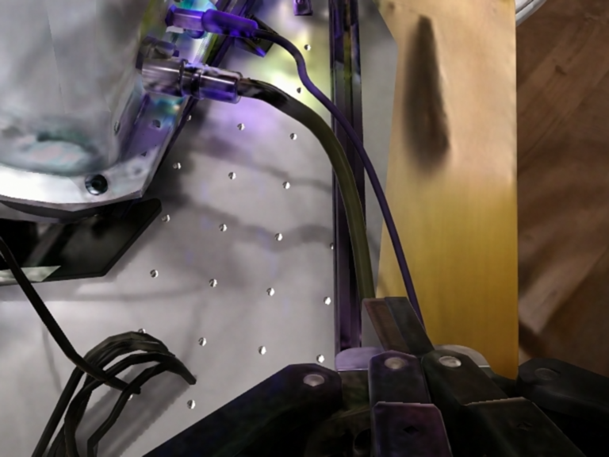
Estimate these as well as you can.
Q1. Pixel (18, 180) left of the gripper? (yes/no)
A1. Yes

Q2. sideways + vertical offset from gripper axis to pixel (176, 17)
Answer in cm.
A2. Left by 9.4cm, up by 10.5cm

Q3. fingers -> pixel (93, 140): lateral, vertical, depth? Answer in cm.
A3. Left by 13.7cm, up by 3.5cm, forward by 18.0cm

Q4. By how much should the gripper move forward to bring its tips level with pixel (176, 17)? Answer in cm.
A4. ~23.0cm

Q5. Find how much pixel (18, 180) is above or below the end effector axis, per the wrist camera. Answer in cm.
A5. Up by 0.8cm

